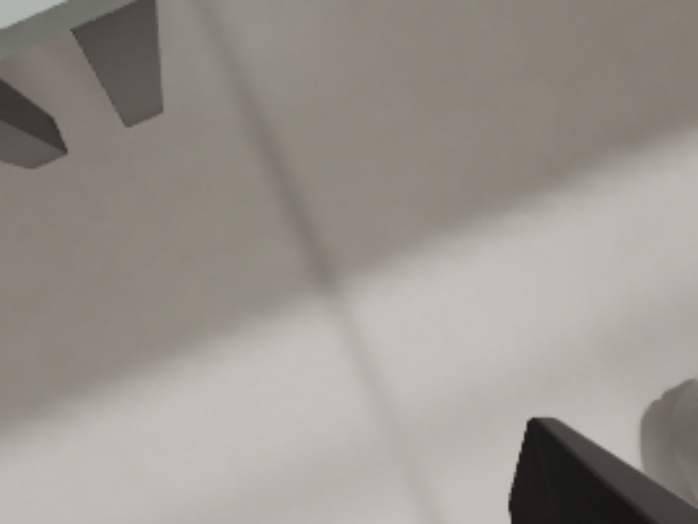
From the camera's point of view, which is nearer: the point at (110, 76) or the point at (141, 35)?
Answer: the point at (141, 35)
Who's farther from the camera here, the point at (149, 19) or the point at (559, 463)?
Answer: the point at (149, 19)
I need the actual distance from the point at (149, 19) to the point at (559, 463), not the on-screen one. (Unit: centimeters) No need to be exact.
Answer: 36 cm
